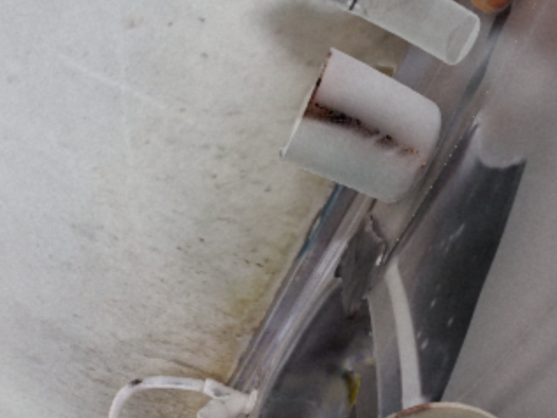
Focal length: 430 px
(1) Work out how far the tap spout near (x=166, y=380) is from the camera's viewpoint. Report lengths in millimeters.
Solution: 637 millimetres
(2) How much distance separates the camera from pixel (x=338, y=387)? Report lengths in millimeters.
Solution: 596 millimetres
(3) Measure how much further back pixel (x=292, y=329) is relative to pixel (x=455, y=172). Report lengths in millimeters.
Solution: 288 millimetres
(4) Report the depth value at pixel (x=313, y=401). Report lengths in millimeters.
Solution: 608 millimetres
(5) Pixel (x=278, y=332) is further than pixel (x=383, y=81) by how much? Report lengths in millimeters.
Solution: 265 millimetres
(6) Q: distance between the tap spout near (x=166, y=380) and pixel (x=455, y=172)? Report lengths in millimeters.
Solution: 545 millimetres
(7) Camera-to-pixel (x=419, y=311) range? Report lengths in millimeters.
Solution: 285 millimetres
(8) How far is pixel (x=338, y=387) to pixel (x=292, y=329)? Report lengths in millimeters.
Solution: 114 millimetres
